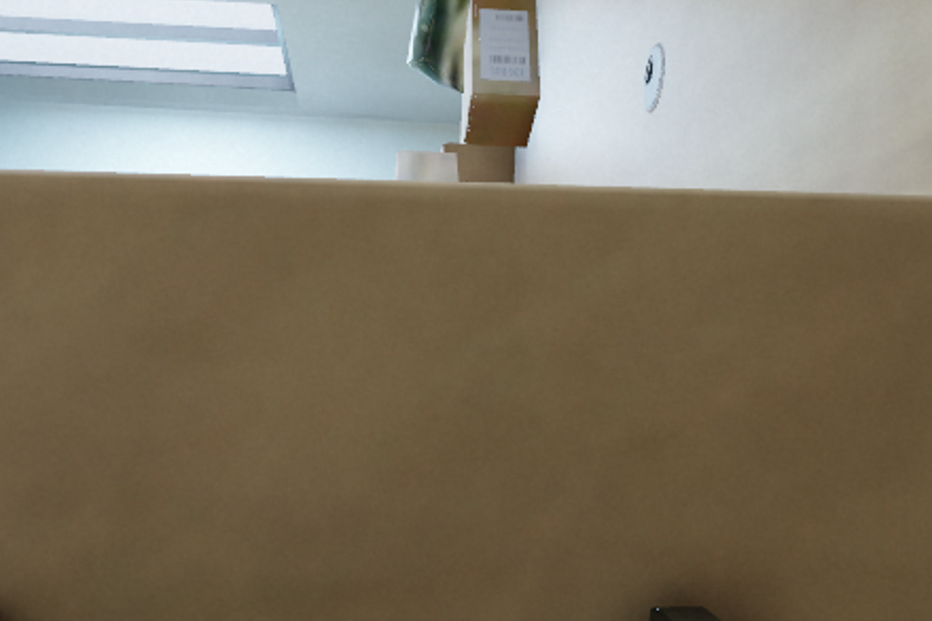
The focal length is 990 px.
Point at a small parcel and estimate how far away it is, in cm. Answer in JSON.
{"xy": [486, 117], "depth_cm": 141.4}
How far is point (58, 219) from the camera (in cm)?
12.9
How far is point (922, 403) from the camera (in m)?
0.129
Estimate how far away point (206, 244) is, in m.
0.129
